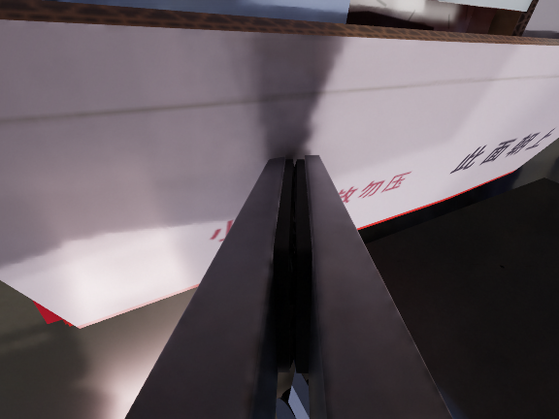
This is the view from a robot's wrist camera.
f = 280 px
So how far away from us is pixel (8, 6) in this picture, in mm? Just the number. 32
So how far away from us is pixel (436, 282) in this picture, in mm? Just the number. 283
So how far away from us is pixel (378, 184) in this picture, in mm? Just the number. 118
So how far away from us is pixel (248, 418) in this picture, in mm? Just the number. 18
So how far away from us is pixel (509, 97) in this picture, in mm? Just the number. 110
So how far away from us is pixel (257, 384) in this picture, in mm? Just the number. 22
